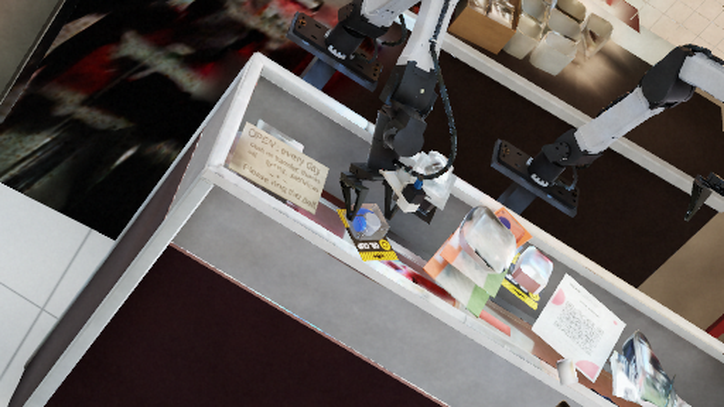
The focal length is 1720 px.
Of the two, the blister pack @ (491, 259) and the cardboard box @ (471, 19), the farther is the cardboard box.
The blister pack @ (491, 259) measures 0.12 m across.
Taking depth into account, the shiny plastic pack @ (652, 373) and the blister pack @ (491, 259) are 0.41 m apart.
